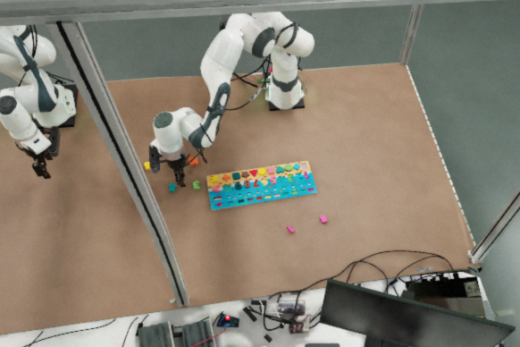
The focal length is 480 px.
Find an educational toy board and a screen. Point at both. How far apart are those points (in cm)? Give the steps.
Educational toy board: at (259, 193), depth ~ 203.9 cm
Screen: at (379, 317), depth ~ 147.0 cm
Offset across the image ~ 60.2 cm
Depth offset = 203.9 - 147.0 = 56.9 cm
Distance = sqrt(offset across the image**2 + depth offset**2) = sqrt(60.2**2 + 56.9**2) = 82.8 cm
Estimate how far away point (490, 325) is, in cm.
132.1
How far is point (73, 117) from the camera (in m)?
2.181
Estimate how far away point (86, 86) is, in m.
0.873
